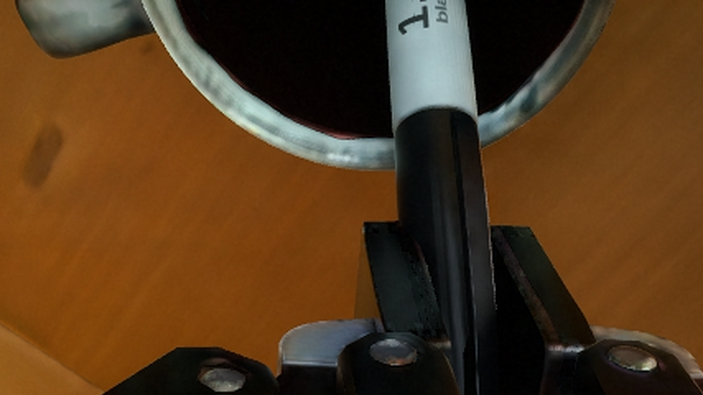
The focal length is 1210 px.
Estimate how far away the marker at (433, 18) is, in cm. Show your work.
Real size: about 1.1 cm
Endpoints: (387, 23), (465, 16)
Size in pixels = sqrt((465 - 387)^2 + (23 - 16)^2) = 78 px
Distance from the camera = focal length * real size / size in pixels = 1210 * 1.1 / 78 = 17.1 cm
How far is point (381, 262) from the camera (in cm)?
15.4
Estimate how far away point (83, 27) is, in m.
0.199
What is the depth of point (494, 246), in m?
0.159
